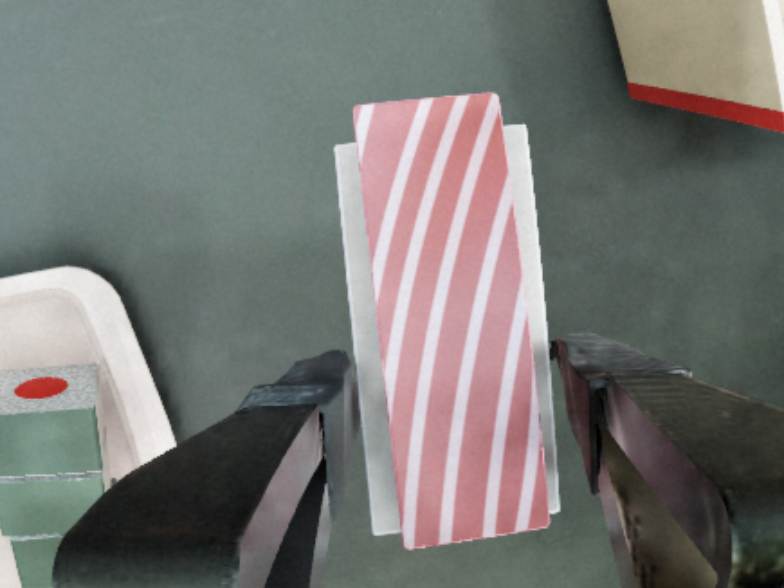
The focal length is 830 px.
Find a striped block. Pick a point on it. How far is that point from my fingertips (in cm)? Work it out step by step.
Where the fingertips would meet: at (450, 359), depth ≈ 15.2 cm
Striped block: at (424, 240), depth ≈ 13.6 cm
Forward = object depth - fingertip depth = 13.6 - 15.2 = -1.6 cm
Right of the fingertips ≈ -0.6 cm
Down from the fingertips ≈ -2.0 cm
Straight-line distance = sqrt(forward^2 + right^2 + down^2) = sqrt((-1.6)^2 + (-0.6)^2 + (-2.0)^2) = 2.6 cm
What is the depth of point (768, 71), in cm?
20.7
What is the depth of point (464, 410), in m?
0.13
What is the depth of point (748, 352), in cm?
35.9
